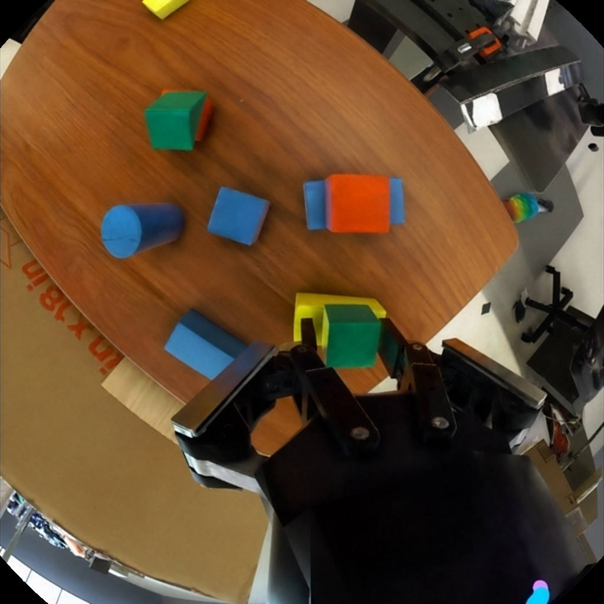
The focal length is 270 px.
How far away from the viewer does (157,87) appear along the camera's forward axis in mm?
141

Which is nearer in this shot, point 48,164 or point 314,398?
point 314,398

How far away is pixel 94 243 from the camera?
0.181 m

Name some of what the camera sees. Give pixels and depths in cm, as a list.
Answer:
- green block [174, 115]: 11.3 cm
- red cube [344, 209]: 12.3 cm
- blue cylinder [140, 230]: 12.2 cm
- seat [561, 316]: 86.0 cm
- green cube [353, 343]: 14.8 cm

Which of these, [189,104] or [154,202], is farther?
[154,202]

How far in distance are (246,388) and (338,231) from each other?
82 millimetres

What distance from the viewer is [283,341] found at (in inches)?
8.42

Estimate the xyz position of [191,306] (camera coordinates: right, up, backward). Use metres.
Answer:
(-0.087, -0.003, -0.202)

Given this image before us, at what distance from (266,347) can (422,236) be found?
0.145 meters

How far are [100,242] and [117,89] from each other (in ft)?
0.437

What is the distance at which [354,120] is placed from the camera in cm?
15.8

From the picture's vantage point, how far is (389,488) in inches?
1.54

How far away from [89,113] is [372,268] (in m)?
0.275

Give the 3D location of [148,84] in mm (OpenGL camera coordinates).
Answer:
(-120, 169, -139)

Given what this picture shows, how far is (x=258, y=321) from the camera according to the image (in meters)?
0.208

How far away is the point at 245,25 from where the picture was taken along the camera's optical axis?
0.414ft

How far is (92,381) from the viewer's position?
19.4cm

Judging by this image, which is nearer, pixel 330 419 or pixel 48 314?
pixel 330 419
